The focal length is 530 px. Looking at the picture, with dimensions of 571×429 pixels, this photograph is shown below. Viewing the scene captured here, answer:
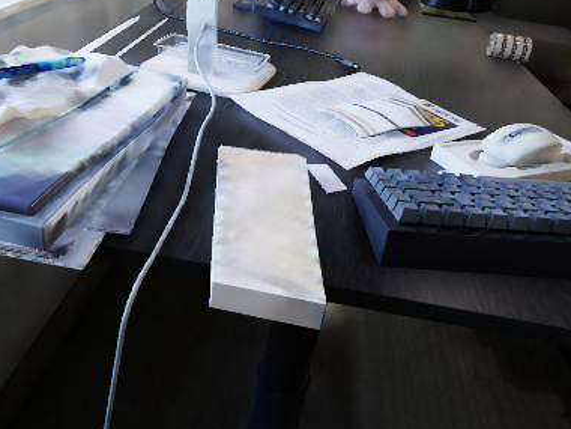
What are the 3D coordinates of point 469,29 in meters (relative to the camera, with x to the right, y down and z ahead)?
(0.467, -0.470, 1.376)

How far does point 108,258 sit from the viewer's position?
1.376 feet

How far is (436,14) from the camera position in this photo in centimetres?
145.4

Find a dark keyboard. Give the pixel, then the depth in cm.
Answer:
[410,199], 47.4 cm

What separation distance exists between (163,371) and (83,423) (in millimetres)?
208

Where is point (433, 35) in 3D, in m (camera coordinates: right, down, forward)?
(0.343, -0.416, 1.254)

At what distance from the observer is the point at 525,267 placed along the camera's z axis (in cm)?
46.1

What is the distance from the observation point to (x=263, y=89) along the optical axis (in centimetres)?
77.4

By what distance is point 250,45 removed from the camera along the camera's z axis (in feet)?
3.15

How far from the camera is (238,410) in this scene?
3.805ft

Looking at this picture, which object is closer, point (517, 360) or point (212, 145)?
point (212, 145)

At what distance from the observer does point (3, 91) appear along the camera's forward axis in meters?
0.51

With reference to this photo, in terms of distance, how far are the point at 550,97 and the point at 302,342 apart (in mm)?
649

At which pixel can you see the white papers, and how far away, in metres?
(341,140), 0.641 metres

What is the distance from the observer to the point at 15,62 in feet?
1.89

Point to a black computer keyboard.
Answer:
(322, 0)

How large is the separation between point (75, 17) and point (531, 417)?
134.5 centimetres

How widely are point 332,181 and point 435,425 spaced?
34.63 inches

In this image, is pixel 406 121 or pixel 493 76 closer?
pixel 406 121

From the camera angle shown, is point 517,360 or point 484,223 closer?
point 484,223
